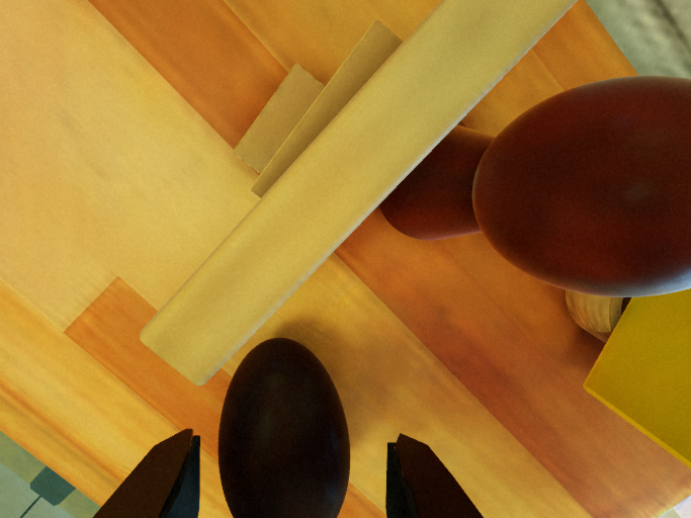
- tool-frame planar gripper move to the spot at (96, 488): Left 7.8 centimetres / down 3.9 centimetres.
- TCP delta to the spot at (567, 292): Right 9.6 centimetres / up 4.2 centimetres / forward 2.4 centimetres.
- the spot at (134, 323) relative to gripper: Left 5.7 centimetres / up 3.0 centimetres / forward 2.4 centimetres.
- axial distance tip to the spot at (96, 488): 2.4 centimetres.
